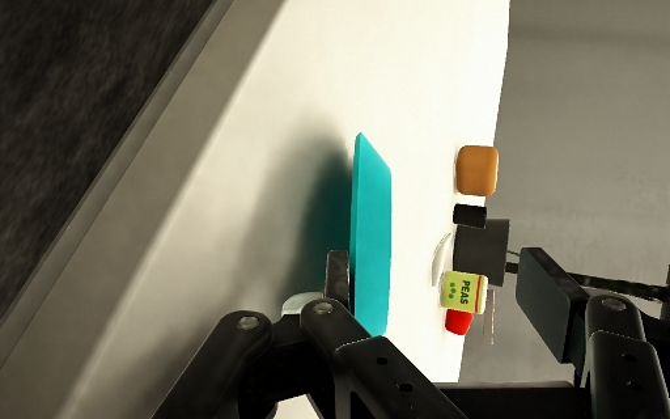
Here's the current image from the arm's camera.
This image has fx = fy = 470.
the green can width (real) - 5.2 cm.
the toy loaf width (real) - 4.8 cm.
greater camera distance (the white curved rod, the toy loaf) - The toy loaf.
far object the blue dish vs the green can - The green can.
